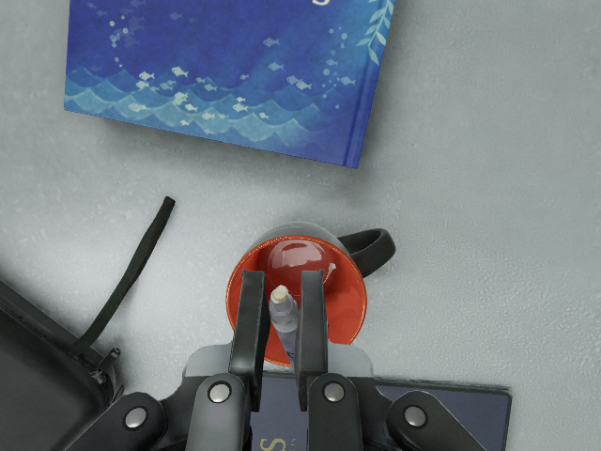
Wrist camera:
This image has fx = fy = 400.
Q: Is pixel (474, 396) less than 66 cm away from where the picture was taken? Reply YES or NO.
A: YES
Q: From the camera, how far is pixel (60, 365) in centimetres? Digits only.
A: 30.5
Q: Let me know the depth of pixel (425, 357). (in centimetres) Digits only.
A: 35.0
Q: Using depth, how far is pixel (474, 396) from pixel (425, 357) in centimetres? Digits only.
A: 5.5
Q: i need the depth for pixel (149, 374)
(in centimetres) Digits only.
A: 35.6
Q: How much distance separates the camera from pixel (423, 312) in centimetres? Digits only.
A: 34.1
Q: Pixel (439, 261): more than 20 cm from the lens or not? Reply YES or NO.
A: YES
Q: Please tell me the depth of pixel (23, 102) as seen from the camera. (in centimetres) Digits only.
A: 30.6
